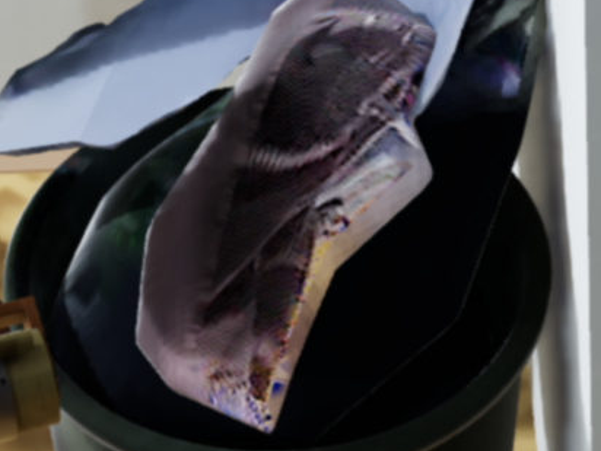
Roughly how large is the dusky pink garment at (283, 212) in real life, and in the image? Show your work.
Real size ≈ 31.3 cm
Endpoints: (178, 393), (404, 6)
Size in pixels = √((404 − 178)² + (393 − 6)²) = 448 px
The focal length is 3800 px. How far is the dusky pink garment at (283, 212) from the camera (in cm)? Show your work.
Depth = focal length × real size / size in pixels = 3800 × 31.3 / 448 = 265.5 cm
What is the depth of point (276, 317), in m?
2.502
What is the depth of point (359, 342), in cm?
262.7
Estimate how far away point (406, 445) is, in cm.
260.1
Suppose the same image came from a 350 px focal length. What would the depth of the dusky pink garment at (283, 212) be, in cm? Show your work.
Depth = focal length × real size / size in pixels = 350 × 31.3 / 448 = 24.5 cm
